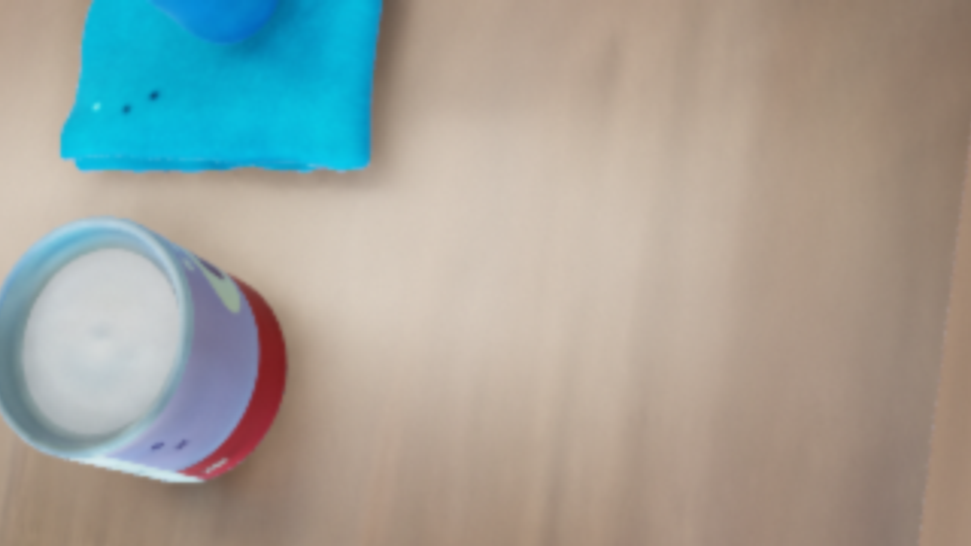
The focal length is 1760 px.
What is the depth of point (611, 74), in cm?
47.6
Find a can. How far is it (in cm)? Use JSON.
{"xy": [141, 383], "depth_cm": 46.8}
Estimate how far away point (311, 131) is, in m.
0.495
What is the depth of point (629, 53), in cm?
47.5
